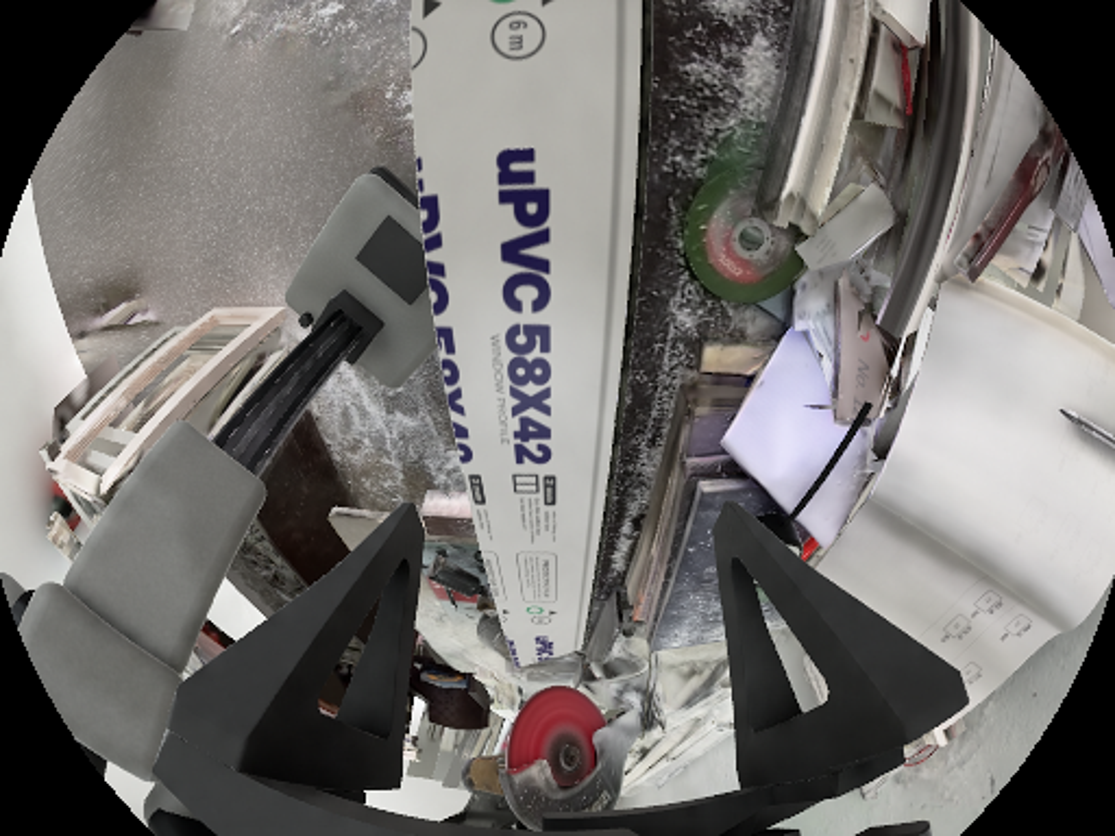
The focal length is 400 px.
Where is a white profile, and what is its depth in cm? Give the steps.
Pixel: (560, 327)
Endpoints: (435, 334), (633, 334)
Size in pixels = 633 - 435 = 198 px
Physical size ≈ 5.9 cm
Distance from the camera = focal length * physical size / size in pixels = 400 * 5.9 / 198 = 11.9 cm
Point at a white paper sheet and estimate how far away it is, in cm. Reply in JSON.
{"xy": [769, 436], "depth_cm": 23.0}
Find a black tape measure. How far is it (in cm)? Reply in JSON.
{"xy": [778, 521], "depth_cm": 24.6}
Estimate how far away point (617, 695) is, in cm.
64.5
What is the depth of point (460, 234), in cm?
9.5
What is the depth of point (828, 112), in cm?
13.9
